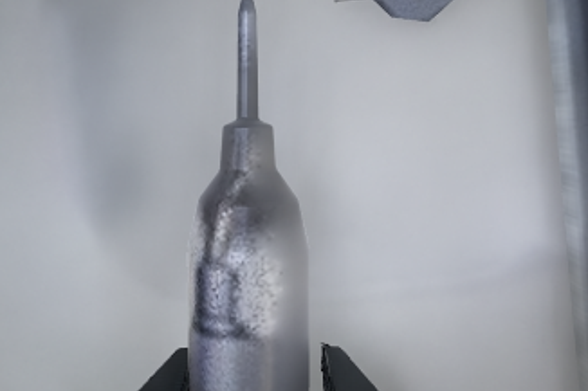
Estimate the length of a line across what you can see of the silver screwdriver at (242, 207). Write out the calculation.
Physical size ≈ 1.6 cm
Opposite edges: (197, 207), (298, 207)
Size in the image = 298 - 197 = 101 px
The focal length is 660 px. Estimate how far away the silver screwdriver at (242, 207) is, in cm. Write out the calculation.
Distance from the camera = focal length * physical size / size in the image = 660 * 1.6 / 101 = 10.5 cm
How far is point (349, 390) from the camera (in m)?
0.097
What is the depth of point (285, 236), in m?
0.099
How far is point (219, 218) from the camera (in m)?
0.099
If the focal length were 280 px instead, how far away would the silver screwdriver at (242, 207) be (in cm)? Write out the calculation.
Distance from the camera = focal length * physical size / size in the image = 280 * 1.6 / 101 = 4.4 cm
